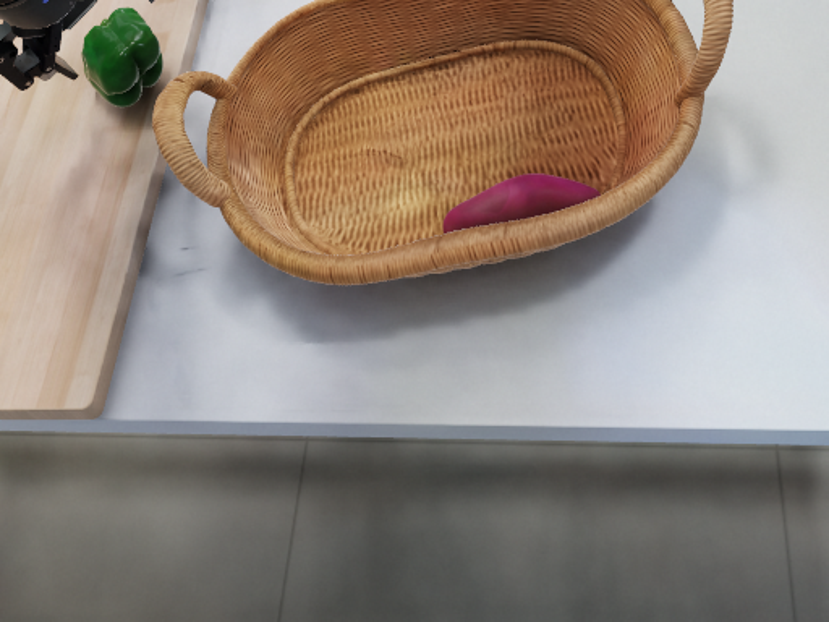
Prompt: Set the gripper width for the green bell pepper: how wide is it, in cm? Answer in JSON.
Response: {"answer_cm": 6.6}

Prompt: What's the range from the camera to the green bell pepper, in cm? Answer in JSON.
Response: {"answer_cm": 76.2}

